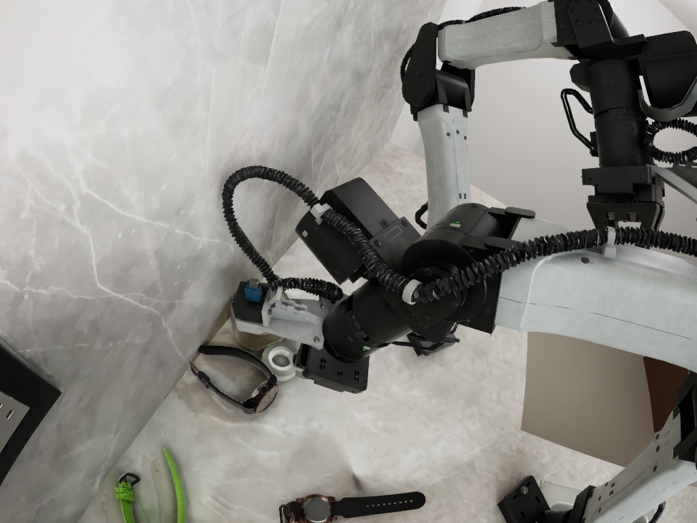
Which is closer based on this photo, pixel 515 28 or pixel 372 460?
pixel 515 28

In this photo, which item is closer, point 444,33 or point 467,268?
point 467,268

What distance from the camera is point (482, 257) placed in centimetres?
15.4

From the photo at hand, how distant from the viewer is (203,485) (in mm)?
273

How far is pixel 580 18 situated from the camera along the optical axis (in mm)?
164

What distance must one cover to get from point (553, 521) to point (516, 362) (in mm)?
314

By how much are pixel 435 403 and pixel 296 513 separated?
0.259m

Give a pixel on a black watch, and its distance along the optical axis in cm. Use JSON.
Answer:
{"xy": [254, 403], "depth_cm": 32.5}

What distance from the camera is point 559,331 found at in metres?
0.148

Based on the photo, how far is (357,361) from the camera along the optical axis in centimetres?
29.8

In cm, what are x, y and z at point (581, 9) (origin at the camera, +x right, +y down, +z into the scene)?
(21.1, -22.7, 15.9)

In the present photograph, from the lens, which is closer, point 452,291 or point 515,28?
point 452,291

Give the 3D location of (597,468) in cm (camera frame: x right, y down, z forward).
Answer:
(50.4, 42.0, 39.0)

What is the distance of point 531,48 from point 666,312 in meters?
0.294

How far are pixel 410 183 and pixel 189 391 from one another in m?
0.723

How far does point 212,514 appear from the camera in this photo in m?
0.252

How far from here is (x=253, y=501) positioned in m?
0.278

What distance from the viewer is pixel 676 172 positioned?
5.79 inches
